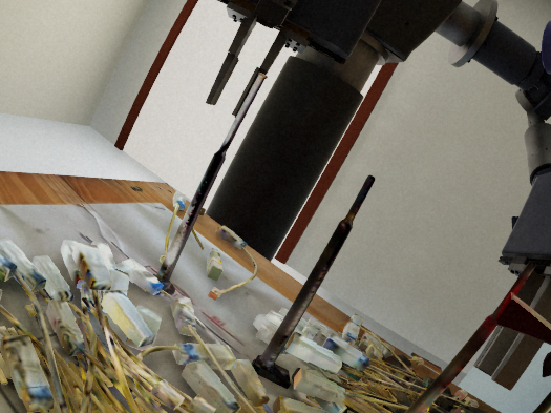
The thin yellowish cable at (225, 235) is at a depth of 37 cm.
The cable harness at (360, 358) sits 22 cm from the camera.
When the spot at (140, 195) and the spot at (181, 274) are compared by camera distance, the farther is the spot at (140, 195).
